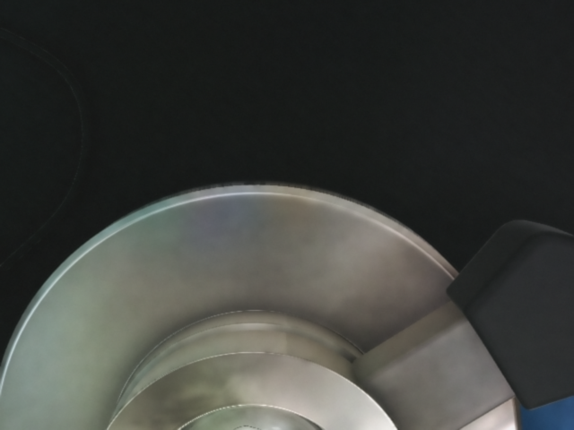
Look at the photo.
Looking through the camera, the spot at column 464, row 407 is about 6.0 in away.
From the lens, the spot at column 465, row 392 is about 6.0 in away.
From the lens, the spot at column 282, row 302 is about 6.8 in away.
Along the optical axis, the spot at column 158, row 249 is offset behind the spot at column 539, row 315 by 0.9 in.
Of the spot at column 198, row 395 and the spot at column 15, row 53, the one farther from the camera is the spot at column 15, row 53.
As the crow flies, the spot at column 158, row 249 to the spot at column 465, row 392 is 3.2 in.
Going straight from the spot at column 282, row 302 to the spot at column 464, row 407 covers 2.0 in.
